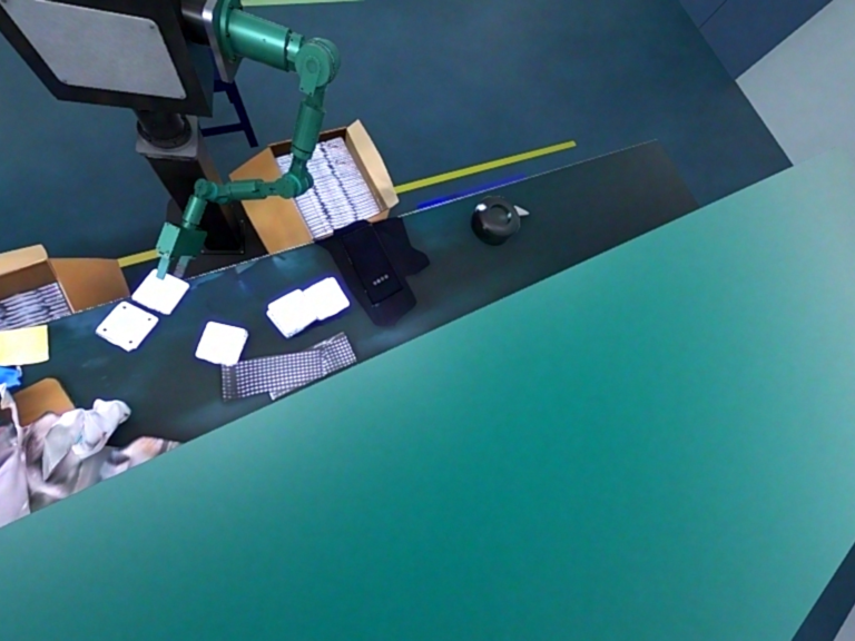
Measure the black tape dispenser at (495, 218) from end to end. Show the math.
Real span ≈ 21.5 cm
Edge pixels: (477, 237), (511, 203)
Span in pixels = √((511 - 477)² + (237 - 203)²) = 48 px
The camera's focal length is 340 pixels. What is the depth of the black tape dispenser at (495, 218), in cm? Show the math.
Distance = focal length × real span / span in pixels = 340 × 21.5 / 48 = 152.3 cm
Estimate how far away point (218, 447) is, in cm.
57.4
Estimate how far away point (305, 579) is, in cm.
55.9
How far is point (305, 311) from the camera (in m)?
1.17
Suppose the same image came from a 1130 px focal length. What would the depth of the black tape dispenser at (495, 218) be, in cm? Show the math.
Distance = focal length × real span / span in pixels = 1130 × 21.5 / 48 = 506.1 cm
